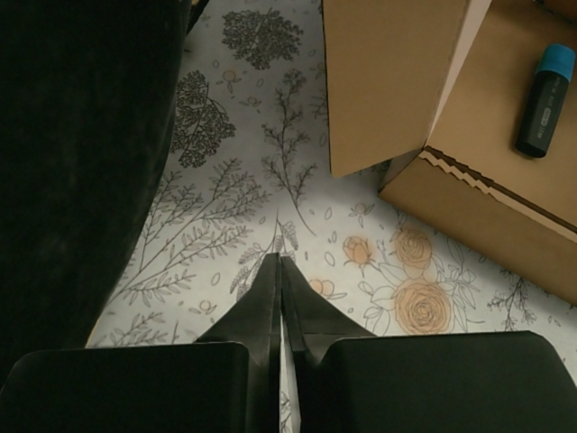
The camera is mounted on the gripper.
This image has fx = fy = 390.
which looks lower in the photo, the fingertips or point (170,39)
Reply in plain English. The fingertips are lower in the photo.
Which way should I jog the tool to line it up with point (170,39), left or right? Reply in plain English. The answer is left.
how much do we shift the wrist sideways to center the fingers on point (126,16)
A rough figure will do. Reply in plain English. Approximately 0.05 meters to the left.
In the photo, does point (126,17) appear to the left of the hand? Yep.
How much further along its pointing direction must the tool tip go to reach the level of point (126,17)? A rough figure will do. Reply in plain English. 0.05 meters or so.
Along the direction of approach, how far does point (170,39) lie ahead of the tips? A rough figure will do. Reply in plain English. 0.08 meters forward.
